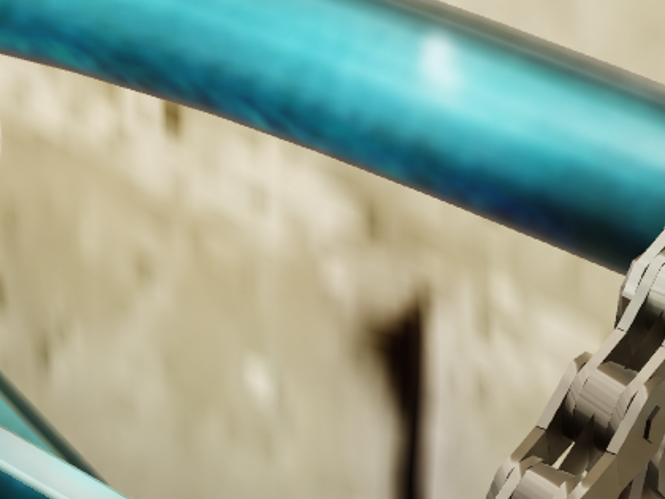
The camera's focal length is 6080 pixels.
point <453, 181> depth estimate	24.5 inches
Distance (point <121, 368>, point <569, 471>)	24.4 inches
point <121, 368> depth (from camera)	45.5 inches
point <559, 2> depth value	40.4 inches
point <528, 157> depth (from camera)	24.2 inches
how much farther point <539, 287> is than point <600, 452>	20.6 inches
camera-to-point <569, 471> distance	21.2 inches
